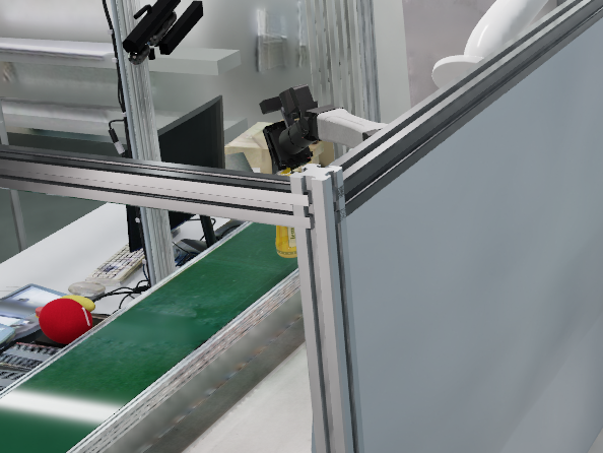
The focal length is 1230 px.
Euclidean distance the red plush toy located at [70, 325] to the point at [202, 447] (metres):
0.7
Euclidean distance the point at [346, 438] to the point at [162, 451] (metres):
1.3
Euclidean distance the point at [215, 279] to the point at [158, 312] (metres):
0.2
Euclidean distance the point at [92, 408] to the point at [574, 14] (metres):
1.2
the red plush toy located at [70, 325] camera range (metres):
3.1
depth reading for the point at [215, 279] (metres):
2.9
